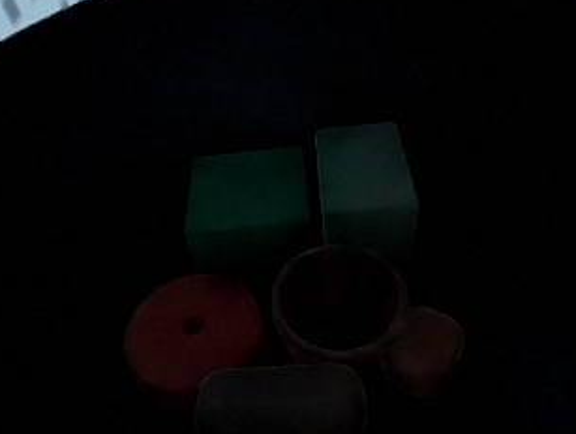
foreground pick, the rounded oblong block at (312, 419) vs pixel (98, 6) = the rounded oblong block at (312, 419)
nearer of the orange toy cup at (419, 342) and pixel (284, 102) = the orange toy cup at (419, 342)
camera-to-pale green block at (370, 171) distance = 12.7cm
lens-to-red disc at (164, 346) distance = 12.1cm
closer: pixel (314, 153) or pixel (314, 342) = pixel (314, 342)
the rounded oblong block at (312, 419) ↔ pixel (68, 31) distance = 12.4cm
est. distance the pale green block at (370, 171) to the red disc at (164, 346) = 6.7cm
